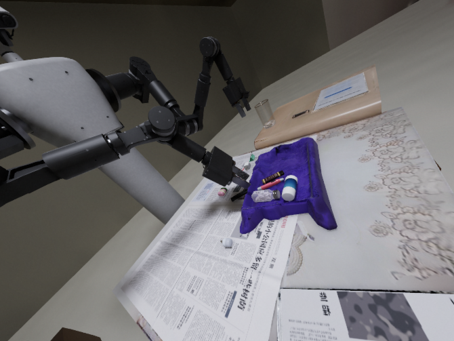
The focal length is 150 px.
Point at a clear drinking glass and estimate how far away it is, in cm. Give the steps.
Location: (261, 108)
Opposite edges: (260, 102), (272, 126)
Size in pixels = √((272 - 260)² + (126 - 102)²) = 27 px
Actual size ≈ 15.2 cm
Distance from the camera = focal length × actual size / size in pixels = 150 × 15.2 / 27 = 84.4 cm
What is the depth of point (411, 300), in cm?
20.4
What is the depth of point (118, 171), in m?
0.673
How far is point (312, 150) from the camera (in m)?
0.520
